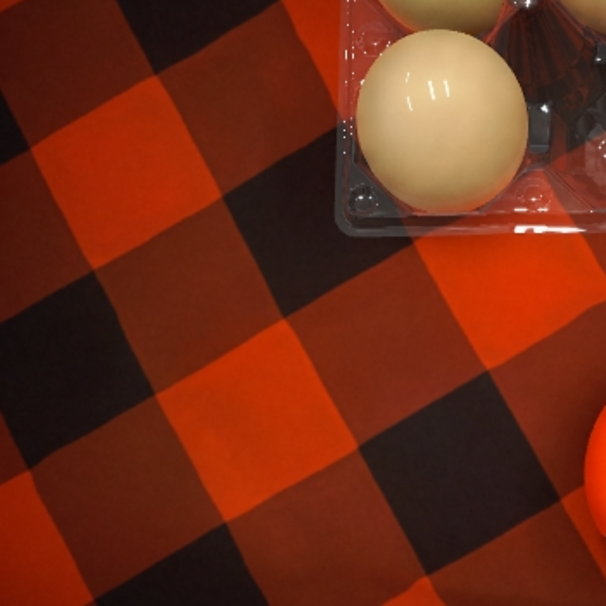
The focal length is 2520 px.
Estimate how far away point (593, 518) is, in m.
0.666
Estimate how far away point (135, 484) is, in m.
0.679
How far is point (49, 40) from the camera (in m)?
0.713
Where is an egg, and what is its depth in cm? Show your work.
Location: (460, 94)
Endpoints: (355, 120), (527, 120)
Size in the image = 527 − 355 = 172 px
True size ≈ 4.4 cm
Distance from the camera = focal length × true size ÷ size in the image = 2520 × 4.4 ÷ 172 = 64.5 cm
